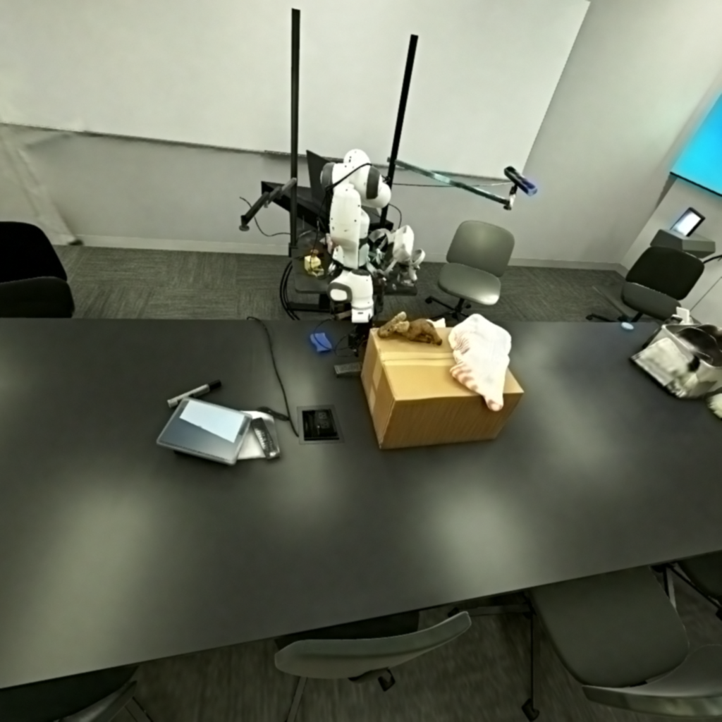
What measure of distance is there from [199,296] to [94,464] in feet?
6.738

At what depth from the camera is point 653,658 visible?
1.101 m

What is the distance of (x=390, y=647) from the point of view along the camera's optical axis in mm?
768

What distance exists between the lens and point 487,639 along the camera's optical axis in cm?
151.7

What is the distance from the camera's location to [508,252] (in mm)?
2888

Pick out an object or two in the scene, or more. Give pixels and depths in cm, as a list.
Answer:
- white rounded gadget (400, 254): 168.2 cm
- container (696, 360): 167.7 cm
- tablet (212, 427): 116.9 cm
- remote control (270, 446): 119.9 cm
- brown toy (398, 328): 126.4 cm

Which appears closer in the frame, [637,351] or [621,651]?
[621,651]

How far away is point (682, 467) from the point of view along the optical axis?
1.434 metres

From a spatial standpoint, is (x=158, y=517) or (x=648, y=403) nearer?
(x=158, y=517)

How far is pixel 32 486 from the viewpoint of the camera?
101.8cm

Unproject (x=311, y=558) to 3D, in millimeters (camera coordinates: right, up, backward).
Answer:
(-137, -544, -993)

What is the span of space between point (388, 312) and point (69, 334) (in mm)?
2215

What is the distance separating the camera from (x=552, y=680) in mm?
1450

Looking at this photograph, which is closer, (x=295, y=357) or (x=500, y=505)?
(x=500, y=505)

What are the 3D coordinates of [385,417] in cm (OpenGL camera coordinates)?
(8.1, -18.9, -120.4)

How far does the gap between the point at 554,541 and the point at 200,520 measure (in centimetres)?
107.4

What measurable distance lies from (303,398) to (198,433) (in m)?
0.395

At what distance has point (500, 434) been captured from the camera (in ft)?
4.631
